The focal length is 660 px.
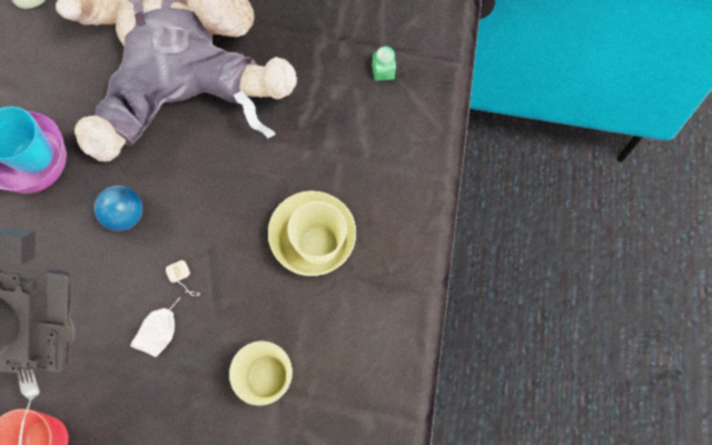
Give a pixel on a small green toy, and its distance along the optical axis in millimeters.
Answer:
(382,56), 964 millimeters

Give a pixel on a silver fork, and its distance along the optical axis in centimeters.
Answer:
[30,394], 78.0 centimeters

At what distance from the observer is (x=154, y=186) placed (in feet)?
3.11

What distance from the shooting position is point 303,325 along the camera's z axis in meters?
0.90

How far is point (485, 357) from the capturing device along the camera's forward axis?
4.767ft

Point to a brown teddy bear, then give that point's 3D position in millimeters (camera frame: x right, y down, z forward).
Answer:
(165,38), at (-267, -258, 918)

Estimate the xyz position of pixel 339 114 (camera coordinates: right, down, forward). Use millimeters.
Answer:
(-24, -164, 992)

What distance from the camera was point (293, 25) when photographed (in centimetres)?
103.3

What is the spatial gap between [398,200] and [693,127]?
3.462 ft

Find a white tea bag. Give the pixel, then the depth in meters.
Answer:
[160,325], 0.886 meters

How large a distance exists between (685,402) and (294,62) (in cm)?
112.8

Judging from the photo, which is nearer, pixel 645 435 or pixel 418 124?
pixel 418 124

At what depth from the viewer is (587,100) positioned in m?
1.35

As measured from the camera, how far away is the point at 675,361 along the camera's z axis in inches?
57.83

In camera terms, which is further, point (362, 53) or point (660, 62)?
point (660, 62)

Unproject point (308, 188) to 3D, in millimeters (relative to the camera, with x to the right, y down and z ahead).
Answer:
(-69, -49, 956)

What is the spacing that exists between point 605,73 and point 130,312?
38.44 inches

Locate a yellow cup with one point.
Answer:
[250,372]

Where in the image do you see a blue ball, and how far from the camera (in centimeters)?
(116, 206), 87.5 centimeters

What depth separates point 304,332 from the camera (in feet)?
2.94

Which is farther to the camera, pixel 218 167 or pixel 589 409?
pixel 589 409

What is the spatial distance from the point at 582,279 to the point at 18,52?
4.005 feet

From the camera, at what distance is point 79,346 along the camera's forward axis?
2.884 feet
